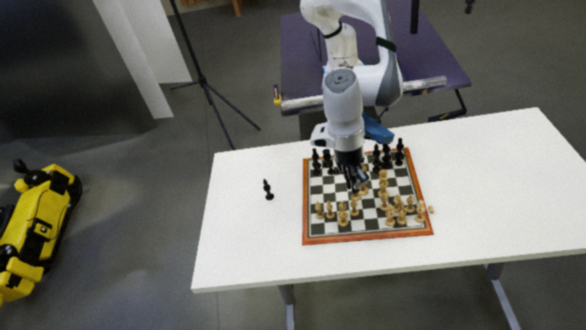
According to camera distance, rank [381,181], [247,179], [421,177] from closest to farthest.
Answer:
[381,181] < [421,177] < [247,179]

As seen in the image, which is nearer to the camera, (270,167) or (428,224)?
(428,224)

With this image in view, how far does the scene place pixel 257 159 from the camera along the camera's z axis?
1.458 meters

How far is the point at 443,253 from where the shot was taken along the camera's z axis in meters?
1.047

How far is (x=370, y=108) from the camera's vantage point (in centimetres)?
226.0

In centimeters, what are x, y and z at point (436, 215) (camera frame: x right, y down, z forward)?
(42.2, 15.0, 113.9)

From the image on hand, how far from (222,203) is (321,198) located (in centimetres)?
34.2

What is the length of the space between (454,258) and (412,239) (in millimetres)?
118

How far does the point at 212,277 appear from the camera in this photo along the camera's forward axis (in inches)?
43.96

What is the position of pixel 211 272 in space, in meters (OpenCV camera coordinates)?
(-0.239, 0.314, 1.129)

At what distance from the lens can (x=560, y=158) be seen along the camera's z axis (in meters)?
1.214

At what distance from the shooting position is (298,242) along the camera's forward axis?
1.155 meters

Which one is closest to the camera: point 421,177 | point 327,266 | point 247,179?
point 327,266

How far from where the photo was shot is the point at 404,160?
1306mm

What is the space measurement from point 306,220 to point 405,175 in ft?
1.172

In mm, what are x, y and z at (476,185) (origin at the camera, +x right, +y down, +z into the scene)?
(566, 64, 1193)

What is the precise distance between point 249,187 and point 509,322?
113.9 centimetres

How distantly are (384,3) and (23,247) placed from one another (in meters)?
2.121

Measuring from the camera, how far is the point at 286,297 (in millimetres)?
1654

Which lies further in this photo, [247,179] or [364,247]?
[247,179]

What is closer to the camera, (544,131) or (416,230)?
(416,230)

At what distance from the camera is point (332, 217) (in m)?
1.177

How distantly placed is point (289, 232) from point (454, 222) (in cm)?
48.2
